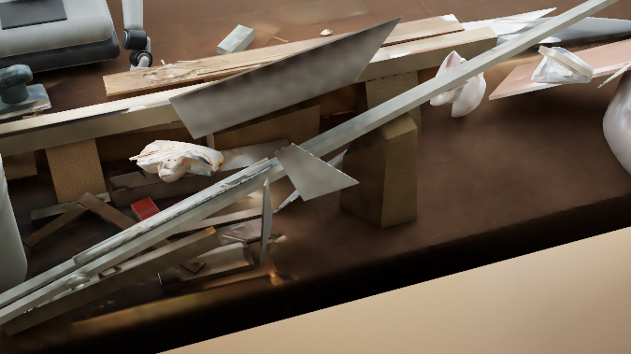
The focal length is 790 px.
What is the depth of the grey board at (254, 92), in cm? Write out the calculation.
Physical size ≈ 49.4 cm
Endpoints: (181, 119), (379, 48)
Size in the image = sqrt((379 - 181)^2 + (119 - 48)^2) = 210 px
Distance from the camera = focal length * physical size / size in the image = 790 * 49.4 / 210 = 185.8 cm
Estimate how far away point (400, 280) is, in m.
2.093
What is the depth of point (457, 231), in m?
2.219
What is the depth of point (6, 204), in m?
1.871
